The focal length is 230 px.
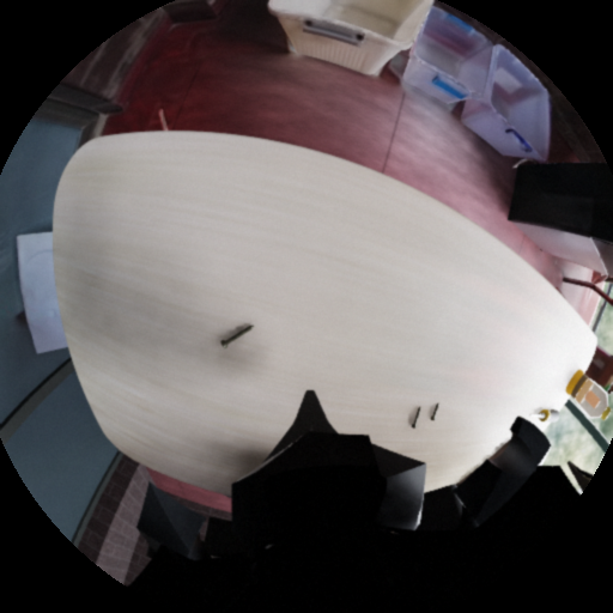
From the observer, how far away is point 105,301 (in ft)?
0.43

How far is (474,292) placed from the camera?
0.13 meters

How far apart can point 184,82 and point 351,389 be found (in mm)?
851

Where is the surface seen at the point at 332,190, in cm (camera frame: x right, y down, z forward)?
(1.4, -6.1, 11.1)

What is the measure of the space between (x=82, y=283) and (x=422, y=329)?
26.9cm

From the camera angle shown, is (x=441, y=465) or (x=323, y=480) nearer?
(x=323, y=480)

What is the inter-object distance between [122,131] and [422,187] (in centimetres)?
94.3

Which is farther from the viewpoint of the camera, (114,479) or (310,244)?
(114,479)

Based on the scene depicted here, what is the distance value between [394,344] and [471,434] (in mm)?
197

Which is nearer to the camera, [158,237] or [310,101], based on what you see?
[158,237]

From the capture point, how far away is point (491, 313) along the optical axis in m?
0.14

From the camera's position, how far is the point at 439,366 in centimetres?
15.4

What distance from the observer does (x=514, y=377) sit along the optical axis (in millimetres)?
166

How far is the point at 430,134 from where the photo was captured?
17.68 inches

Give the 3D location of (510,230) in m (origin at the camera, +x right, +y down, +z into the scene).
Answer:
(0.702, -0.262, 0.538)

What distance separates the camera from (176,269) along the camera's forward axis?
125 mm

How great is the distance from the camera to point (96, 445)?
752mm
